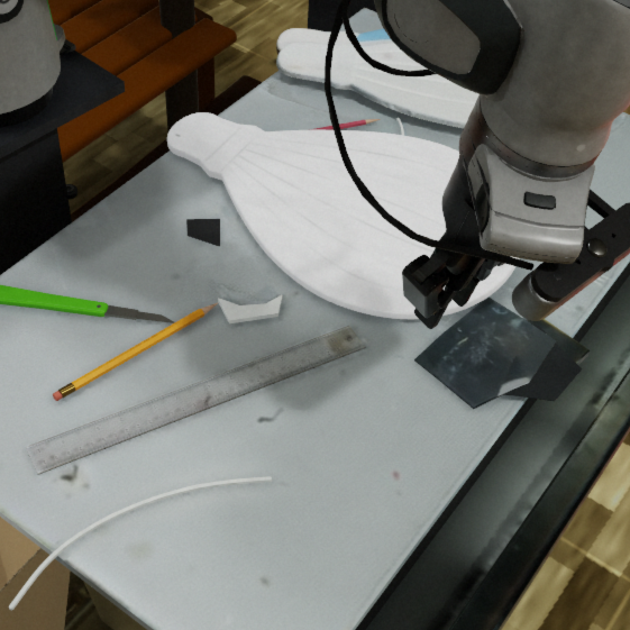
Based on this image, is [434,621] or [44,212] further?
[44,212]

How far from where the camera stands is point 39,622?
3.382ft

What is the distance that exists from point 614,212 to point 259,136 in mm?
515

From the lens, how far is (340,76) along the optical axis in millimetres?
1250

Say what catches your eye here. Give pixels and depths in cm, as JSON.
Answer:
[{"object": "long white strip", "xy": [143, 504], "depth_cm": 86.5}, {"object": "ruler", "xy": [318, 348], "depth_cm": 98.7}, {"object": "green utility knife", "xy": [36, 302], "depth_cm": 100.2}, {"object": "white foam scrap", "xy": [254, 312], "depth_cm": 100.9}, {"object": "yellow pencil", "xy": [197, 316], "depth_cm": 100.1}]

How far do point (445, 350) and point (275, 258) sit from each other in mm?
192

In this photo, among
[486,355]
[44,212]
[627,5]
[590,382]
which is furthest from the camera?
[44,212]

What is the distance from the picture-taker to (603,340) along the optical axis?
1.09m

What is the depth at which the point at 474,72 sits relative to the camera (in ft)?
2.12

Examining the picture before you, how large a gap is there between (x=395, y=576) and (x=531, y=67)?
0.43 metres

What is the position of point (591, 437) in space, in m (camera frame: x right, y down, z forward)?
(0.248, 0.110, 0.969)

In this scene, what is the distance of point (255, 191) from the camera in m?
1.11

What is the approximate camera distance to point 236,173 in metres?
1.13

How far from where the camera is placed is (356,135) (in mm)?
1170

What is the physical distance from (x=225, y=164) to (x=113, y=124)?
0.39 metres

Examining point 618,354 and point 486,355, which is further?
point 618,354

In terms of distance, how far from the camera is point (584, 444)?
37.94 inches

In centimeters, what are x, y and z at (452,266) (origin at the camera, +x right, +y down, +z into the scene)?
(10.0, -3.5, 79.3)
